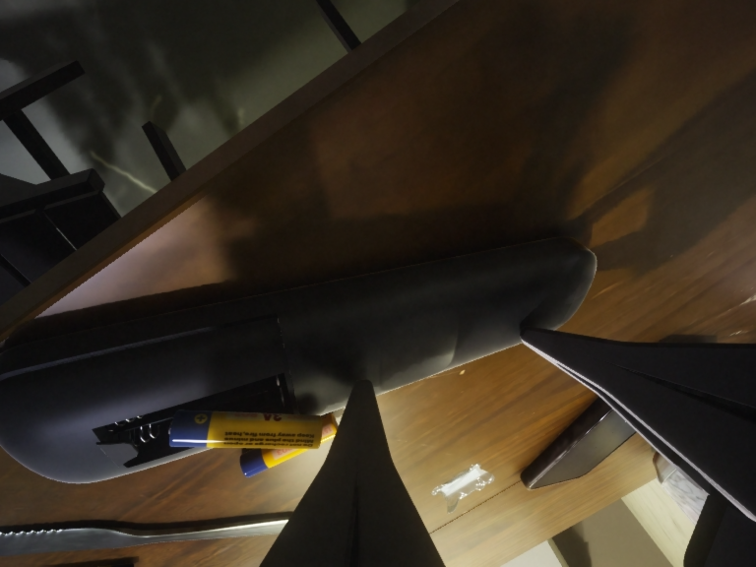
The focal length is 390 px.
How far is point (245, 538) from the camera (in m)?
0.23
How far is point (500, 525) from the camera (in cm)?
43.4
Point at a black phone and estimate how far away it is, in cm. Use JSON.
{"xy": [572, 458], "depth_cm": 31.6}
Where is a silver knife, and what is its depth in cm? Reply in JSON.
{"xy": [234, 530], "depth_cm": 20.8}
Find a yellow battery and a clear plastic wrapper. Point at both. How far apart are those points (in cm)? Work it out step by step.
Yellow battery: pixel (289, 431), depth ≈ 11.9 cm
Clear plastic wrapper: pixel (465, 486), depth ≈ 30.2 cm
Gap in the image plane ≈ 14.6 cm
Depth gap = 30.2 − 11.9 = 18.3 cm
Straight-line distance = √(gap in the image plane² + depth gap²) = √(14.6² + 18.3²) = 23.4 cm
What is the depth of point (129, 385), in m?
0.10
